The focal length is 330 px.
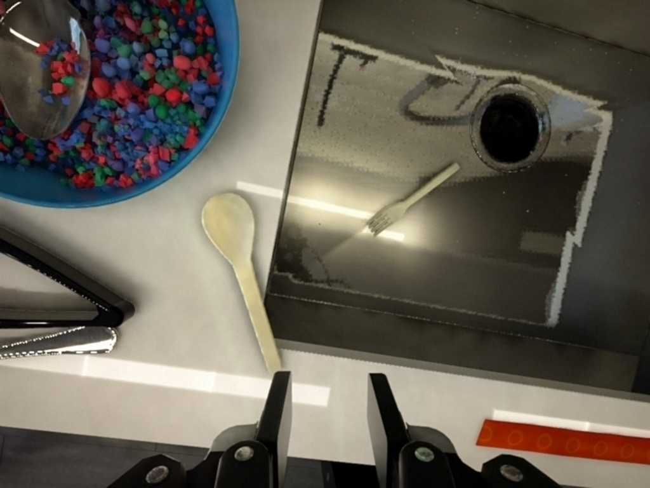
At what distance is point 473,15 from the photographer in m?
0.421

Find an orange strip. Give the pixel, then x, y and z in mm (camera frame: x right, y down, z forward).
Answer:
[502, 429], at (151, 158, 279)

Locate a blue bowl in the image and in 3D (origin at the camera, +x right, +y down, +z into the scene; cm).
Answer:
[46, 189], at (-15.2, -3.0, 18.0)

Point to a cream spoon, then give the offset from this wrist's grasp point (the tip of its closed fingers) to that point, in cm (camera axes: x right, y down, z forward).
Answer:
[226,230], offset (-7.4, -6.9, 11.3)

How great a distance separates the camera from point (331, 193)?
0.420 meters

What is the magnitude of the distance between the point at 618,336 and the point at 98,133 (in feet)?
2.196

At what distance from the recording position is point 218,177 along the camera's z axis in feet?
0.783

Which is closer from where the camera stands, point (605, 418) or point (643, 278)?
point (605, 418)

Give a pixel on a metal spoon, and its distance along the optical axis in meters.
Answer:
[16, 86], 0.175 meters

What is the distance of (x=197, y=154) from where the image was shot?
17.4 cm

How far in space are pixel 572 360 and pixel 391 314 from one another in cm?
21.6

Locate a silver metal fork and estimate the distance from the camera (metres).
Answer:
[99,337], 0.236 metres

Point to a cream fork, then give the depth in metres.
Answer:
(388, 213), 0.430 metres

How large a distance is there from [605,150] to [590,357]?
0.935ft

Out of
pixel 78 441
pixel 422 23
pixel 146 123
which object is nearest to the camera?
pixel 146 123

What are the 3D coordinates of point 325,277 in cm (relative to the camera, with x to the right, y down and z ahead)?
(0.0, 4.3, 42.8)

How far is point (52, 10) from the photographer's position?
175mm

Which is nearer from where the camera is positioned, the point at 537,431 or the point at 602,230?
the point at 537,431

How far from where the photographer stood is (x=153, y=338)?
0.798ft

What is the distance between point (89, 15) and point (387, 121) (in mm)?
321

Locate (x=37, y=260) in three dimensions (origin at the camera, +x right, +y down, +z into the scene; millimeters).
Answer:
(-183, 11, 209)

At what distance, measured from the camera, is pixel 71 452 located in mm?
1087

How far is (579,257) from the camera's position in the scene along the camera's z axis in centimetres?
47.1
